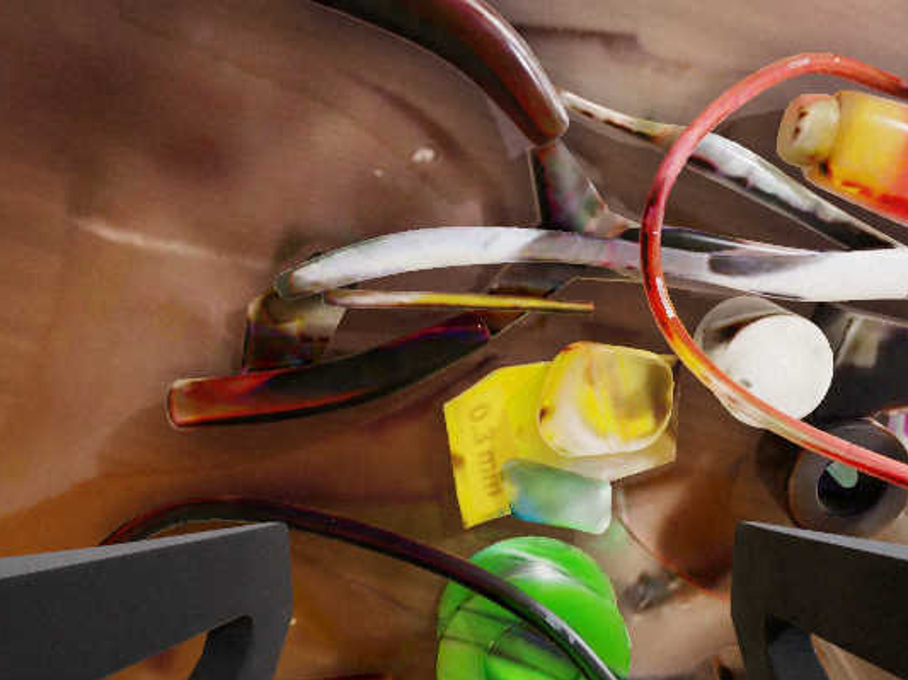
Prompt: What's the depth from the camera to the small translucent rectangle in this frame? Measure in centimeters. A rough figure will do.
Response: 20 cm

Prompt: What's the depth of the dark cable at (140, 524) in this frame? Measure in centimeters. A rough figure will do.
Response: 19 cm

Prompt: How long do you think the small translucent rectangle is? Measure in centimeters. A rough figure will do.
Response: 3 cm

